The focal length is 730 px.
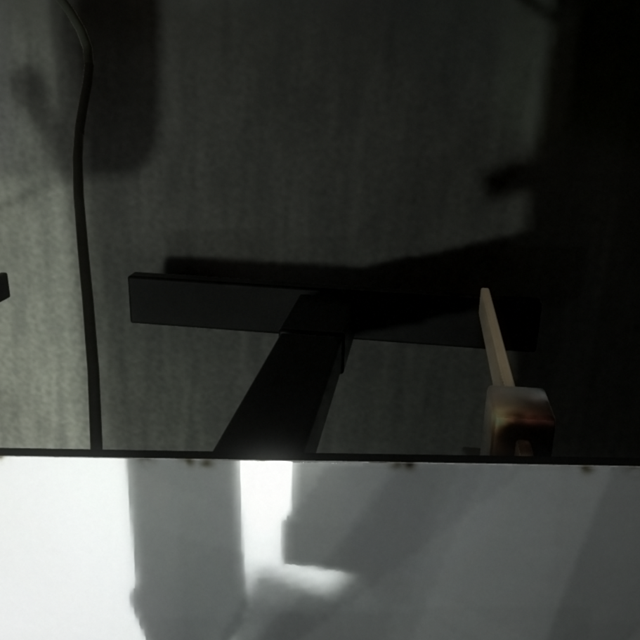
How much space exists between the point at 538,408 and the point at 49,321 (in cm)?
107.0

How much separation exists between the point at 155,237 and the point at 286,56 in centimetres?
32.9

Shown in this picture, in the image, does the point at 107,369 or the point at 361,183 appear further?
the point at 107,369

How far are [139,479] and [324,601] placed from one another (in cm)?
4.3

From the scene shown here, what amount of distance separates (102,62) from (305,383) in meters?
0.59

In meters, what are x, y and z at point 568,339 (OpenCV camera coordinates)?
(0.368, 0.029, 1.069)

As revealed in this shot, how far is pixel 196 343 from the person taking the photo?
1.15 metres

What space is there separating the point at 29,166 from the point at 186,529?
1068 mm

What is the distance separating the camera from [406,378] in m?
1.12

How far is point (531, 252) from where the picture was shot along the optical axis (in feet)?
3.39

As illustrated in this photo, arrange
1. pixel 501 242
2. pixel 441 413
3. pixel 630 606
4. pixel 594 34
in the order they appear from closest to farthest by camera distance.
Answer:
pixel 630 606
pixel 594 34
pixel 501 242
pixel 441 413

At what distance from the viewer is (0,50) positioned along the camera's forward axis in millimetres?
1039

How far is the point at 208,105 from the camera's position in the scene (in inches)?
40.38

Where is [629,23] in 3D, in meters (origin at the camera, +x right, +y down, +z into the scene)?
(0.394, -0.378, 0.923)

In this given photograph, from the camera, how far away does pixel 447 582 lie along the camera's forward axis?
0.444 ft

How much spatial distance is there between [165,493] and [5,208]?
43.13 inches

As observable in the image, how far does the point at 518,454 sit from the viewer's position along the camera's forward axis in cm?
21.6

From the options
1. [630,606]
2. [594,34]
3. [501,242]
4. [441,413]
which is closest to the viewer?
[630,606]

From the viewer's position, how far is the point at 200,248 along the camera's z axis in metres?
1.10

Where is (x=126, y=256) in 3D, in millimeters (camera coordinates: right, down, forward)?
(-295, -97, 1117)

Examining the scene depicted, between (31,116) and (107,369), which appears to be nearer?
(31,116)

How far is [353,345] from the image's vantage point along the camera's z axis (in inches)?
43.98

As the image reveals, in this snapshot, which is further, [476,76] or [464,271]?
[464,271]
